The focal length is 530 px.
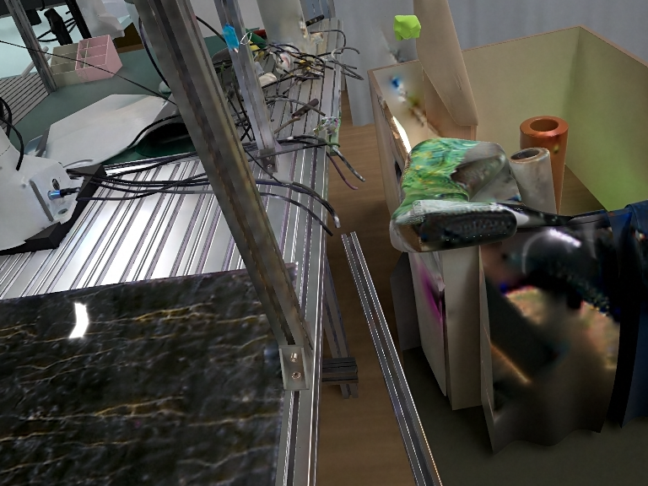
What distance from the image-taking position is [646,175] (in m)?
1.560

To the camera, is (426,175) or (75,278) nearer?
(75,278)

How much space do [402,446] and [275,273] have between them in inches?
37.07

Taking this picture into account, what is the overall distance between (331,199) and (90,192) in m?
1.293

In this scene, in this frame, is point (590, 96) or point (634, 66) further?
point (590, 96)

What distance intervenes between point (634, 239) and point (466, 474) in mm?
629

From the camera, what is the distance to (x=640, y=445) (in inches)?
46.69

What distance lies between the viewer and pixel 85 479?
53.4 centimetres

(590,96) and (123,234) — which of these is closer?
(123,234)

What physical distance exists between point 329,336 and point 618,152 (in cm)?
113.4

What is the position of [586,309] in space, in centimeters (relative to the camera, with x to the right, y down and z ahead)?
(49.7, 12.5, 100.4)

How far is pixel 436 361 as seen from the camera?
1.339 metres

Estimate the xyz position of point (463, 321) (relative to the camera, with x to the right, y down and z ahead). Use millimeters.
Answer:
(302, 169, 1148)

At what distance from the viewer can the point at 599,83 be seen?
172.2 centimetres

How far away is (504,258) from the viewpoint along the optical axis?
3.255 ft

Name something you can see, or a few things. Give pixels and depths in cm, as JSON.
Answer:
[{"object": "green cloth", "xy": [433, 182], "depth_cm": 111.6}]

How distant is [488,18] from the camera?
2.419 m

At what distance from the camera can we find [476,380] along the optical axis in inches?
50.21
